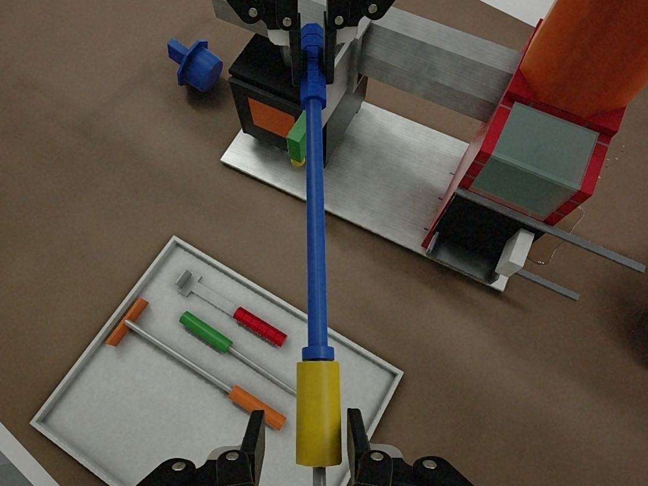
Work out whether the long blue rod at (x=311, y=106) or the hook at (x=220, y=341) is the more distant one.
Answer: the hook
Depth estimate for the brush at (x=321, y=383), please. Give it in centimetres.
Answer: about 19.3 cm
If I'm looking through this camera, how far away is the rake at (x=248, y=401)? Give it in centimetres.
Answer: about 41.1 cm
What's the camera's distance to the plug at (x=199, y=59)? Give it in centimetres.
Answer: about 52.8 cm
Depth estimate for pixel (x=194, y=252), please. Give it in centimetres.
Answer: about 47.9 cm
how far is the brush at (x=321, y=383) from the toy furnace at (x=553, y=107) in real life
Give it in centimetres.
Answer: about 26.1 cm
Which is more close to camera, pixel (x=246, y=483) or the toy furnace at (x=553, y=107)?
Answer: pixel (x=246, y=483)
